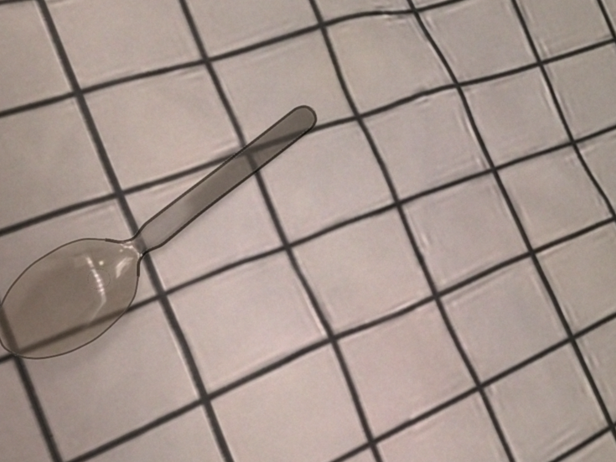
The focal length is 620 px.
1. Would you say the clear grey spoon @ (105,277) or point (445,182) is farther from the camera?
Point (445,182).
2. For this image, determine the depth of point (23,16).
Approx. 0.218 meters.
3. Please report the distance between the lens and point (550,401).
Approx. 0.237 meters.
